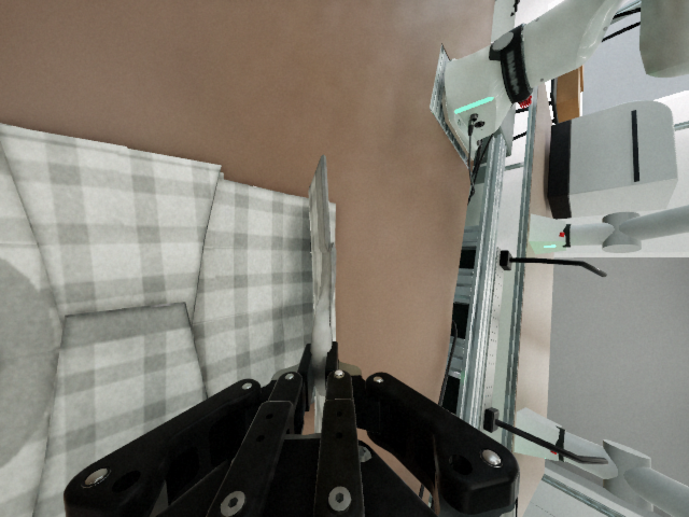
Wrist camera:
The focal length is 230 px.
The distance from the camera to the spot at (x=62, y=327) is 15 centimetres.
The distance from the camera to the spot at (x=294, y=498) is 6 centimetres.
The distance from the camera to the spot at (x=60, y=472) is 15 centimetres.
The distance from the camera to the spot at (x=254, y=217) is 24 centimetres.
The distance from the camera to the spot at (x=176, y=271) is 19 centimetres.
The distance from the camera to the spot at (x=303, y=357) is 14 centimetres.
